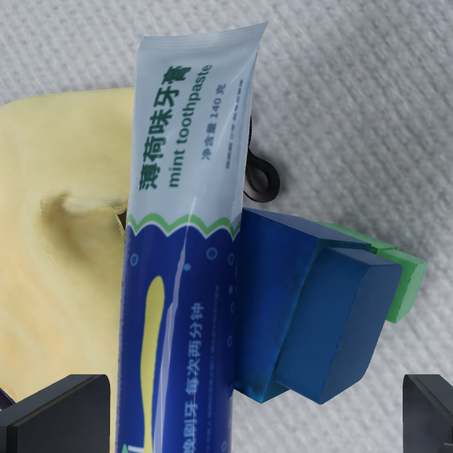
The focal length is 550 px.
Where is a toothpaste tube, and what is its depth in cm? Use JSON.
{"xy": [204, 111], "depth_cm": 17.9}
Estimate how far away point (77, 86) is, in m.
0.364
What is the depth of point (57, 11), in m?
0.367
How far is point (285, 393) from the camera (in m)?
0.331
